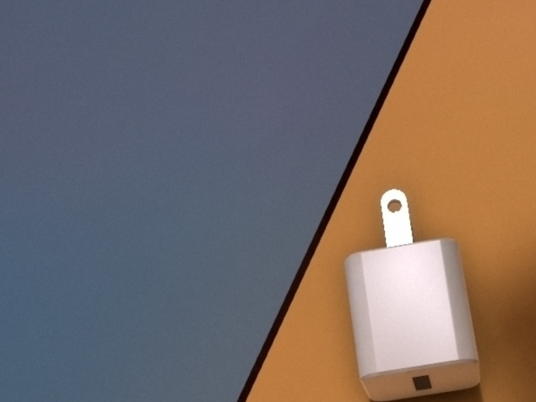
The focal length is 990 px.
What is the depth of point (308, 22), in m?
0.270
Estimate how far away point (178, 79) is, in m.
0.270
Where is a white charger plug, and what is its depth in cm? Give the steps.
Position in the image: (402, 294)
Opposite edges: (391, 189), (423, 395)
Apparent size = √((423 - 391)² + (395 - 189)²) = 208 px
Physical size ≈ 4.7 cm
Depth = focal length · physical size / apparent size = 990 · 4.7 / 208 = 22.4 cm
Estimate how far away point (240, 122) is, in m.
0.263
